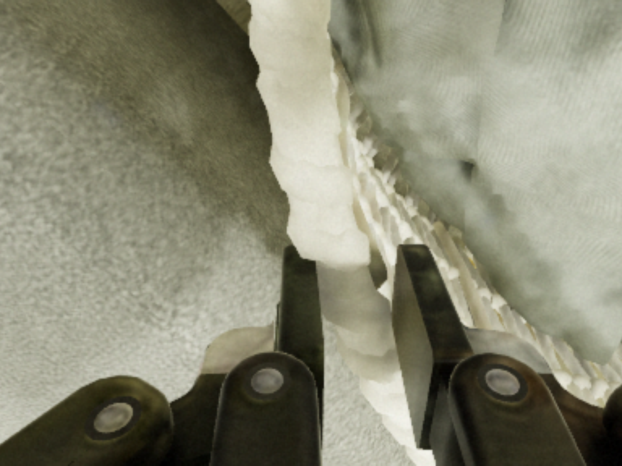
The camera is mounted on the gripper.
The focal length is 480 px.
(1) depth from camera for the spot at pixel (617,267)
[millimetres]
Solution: 253
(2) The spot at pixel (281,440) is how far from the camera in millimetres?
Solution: 54
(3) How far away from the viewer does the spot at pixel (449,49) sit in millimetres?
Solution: 207
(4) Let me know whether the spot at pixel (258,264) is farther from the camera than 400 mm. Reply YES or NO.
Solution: NO
